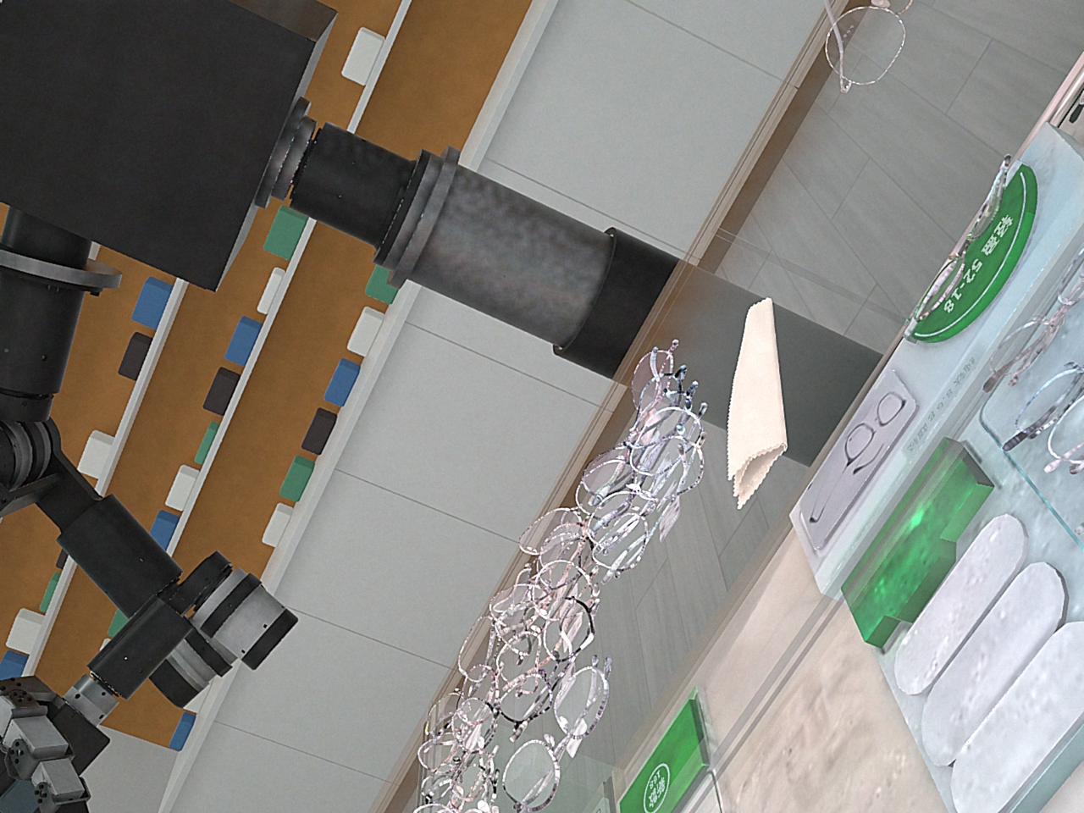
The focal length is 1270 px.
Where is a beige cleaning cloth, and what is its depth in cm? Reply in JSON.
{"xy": [758, 399], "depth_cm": 77.8}
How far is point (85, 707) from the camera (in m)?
1.158
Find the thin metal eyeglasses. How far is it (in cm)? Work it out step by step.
Location: (877, 46)
Endpoints: (825, 46), (902, 46)
Size in the image = 902 − 825 = 77 px
Actual size ≈ 4.8 cm
Depth = focal length × actual size ÷ size in the image = 1270 × 4.8 ÷ 77 = 79.2 cm
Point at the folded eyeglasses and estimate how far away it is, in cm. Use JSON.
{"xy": [531, 792], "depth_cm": 86.6}
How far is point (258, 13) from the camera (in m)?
1.202
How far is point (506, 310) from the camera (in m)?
1.366
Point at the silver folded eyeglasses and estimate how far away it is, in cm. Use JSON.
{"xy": [680, 459], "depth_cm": 83.8}
